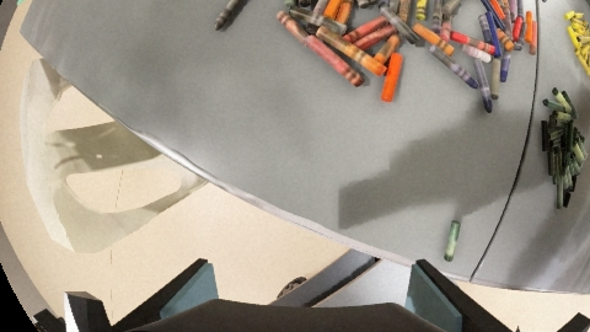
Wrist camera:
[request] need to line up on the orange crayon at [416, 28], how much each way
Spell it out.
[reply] right three inches, up six inches
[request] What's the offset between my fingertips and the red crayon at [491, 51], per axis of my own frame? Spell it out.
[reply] right six inches, up six inches, forward three inches
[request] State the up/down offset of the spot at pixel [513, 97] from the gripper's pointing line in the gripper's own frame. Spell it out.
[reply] up four inches
